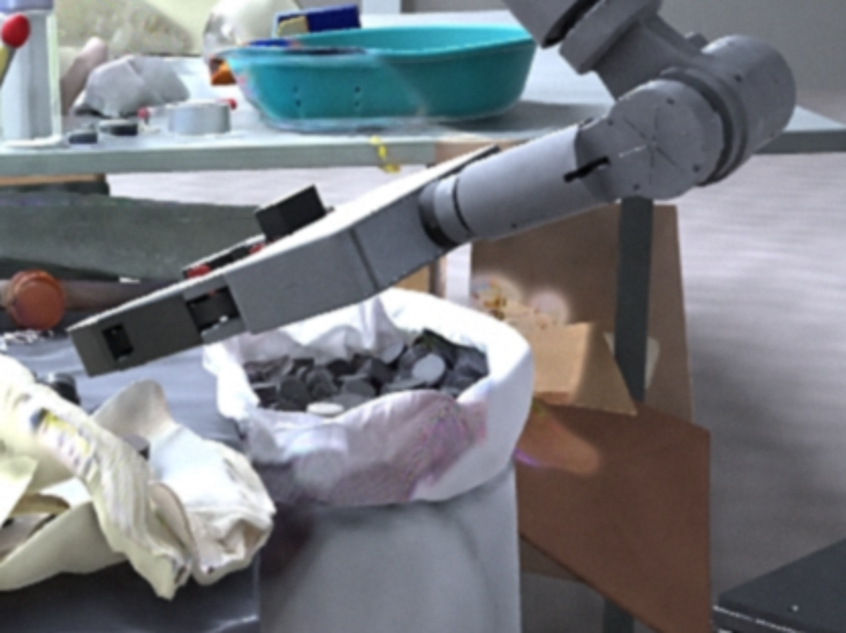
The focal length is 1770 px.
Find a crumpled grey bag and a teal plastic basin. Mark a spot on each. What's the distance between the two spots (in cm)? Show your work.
Crumpled grey bag: pixel (136, 92), depth: about 213.9 cm
Teal plastic basin: pixel (443, 69), depth: about 191.6 cm
Gap across the image: about 33.5 cm
Depth gap = 213.9 - 191.6 = 22.3 cm
Distance = sqrt(gap across the image^2 + depth gap^2) = sqrt(33.5^2 + 22.3^2) = 40.2 cm
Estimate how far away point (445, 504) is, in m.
1.546
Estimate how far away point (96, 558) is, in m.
1.130
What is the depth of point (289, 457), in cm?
151.6
